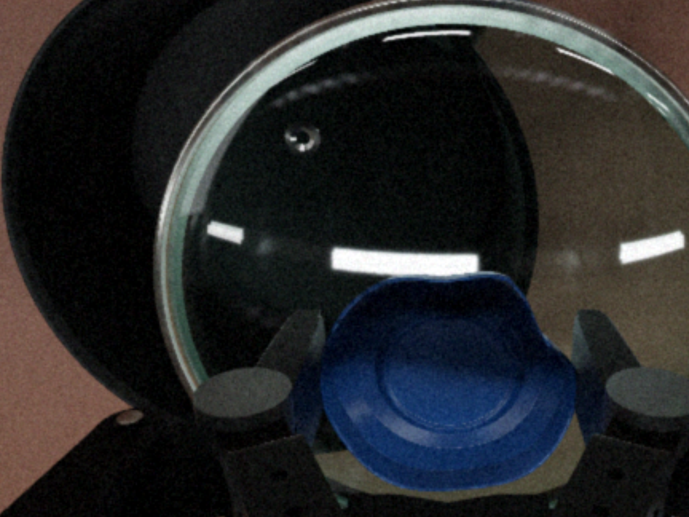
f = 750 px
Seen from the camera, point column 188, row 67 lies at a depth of 31 cm.
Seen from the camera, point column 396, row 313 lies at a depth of 18 cm.
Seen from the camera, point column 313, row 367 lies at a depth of 17 cm.
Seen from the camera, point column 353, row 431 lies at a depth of 19 cm.
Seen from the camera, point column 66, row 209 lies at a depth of 28 cm.
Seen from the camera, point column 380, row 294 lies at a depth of 18 cm.
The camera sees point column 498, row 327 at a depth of 18 cm.
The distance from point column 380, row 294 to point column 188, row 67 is 17 cm.
